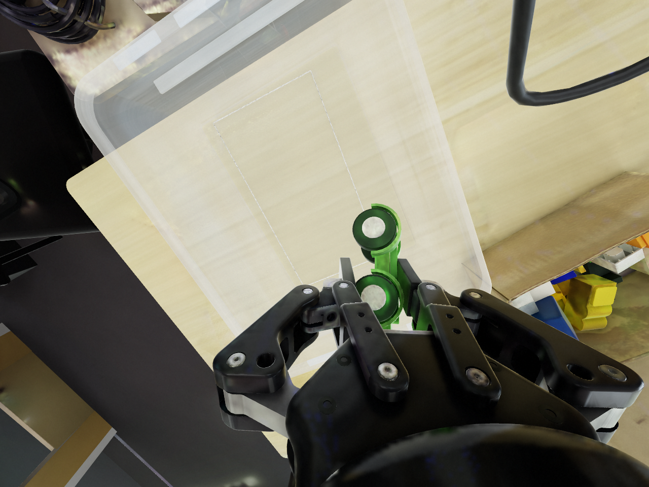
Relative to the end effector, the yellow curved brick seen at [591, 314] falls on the right.
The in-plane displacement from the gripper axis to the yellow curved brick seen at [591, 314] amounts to 31 centimeters right and 12 centimeters down.
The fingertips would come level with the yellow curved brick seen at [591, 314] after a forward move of 12 centimeters.
